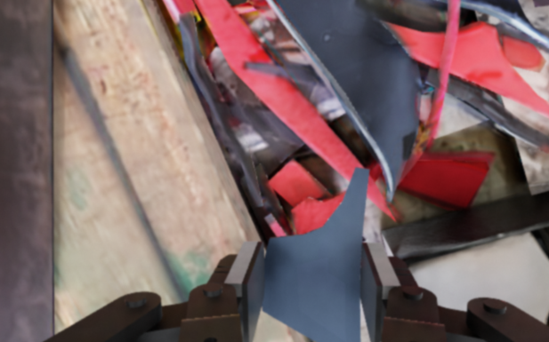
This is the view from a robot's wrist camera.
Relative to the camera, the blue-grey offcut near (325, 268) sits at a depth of 153 millimeters.
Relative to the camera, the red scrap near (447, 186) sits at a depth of 203 millimeters.
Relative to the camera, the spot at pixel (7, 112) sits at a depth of 166 millimeters.
